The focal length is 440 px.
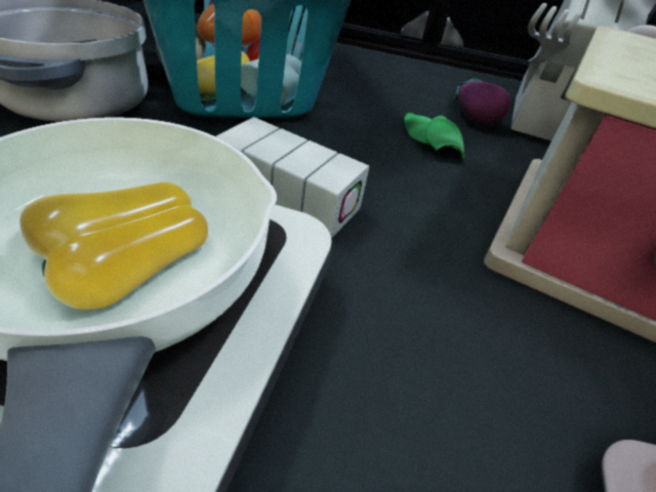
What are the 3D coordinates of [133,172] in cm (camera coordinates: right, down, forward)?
(-8.8, -3.3, 20.1)

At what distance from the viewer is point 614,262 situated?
0.718 ft

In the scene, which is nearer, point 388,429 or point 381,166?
point 388,429

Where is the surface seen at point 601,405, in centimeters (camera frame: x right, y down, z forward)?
(12.1, 7.1, 19.6)

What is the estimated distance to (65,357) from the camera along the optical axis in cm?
11.1

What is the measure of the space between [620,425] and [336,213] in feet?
0.54

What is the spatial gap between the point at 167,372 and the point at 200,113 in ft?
0.82

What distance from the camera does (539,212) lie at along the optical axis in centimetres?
23.4

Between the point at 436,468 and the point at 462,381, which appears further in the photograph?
the point at 462,381

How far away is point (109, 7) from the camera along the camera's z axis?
357mm

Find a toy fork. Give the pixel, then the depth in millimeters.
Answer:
(552,41), 324 millimeters

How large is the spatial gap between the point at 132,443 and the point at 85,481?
0.04 meters

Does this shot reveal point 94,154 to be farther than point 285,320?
Yes

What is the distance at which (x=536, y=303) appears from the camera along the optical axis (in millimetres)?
240

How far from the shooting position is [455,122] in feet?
1.35

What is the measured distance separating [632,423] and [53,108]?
1.244ft

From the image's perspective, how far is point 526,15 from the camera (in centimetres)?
51.3

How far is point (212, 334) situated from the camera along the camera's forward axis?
0.16m
